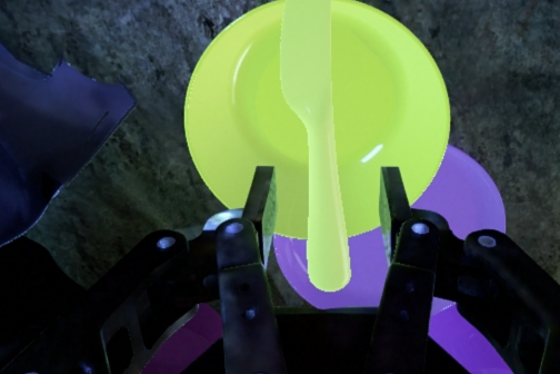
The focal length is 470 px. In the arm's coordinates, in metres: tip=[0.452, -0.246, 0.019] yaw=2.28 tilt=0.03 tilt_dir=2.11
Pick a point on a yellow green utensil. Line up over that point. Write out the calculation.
Yellow green utensil: at (305, 5)
Spot straight below the gripper: (327, 160)
Error right in the image: about -0.009 m
Error up in the image: about 0.066 m
Image right, in the arm's axes = (cos(yaw), sin(yaw)) = (cos(2.28), sin(2.28)) = (-0.651, 0.759)
Image up, in the arm's axes = (-sin(yaw), cos(yaw)) = (-0.759, -0.651)
Move = error right * image right + error up * image up = -0.009 * (-0.651, 0.759) + 0.066 * (-0.759, -0.651) = (-0.044, -0.050) m
Target = tip + move = (0.452, -0.246) + (-0.044, -0.050) = (0.408, -0.296) m
Length of the move = sqrt((-0.044)^2 + (-0.050)^2) = 0.067 m
Already lined up (within 0.02 m)? 0.067 >= 0.02, so no
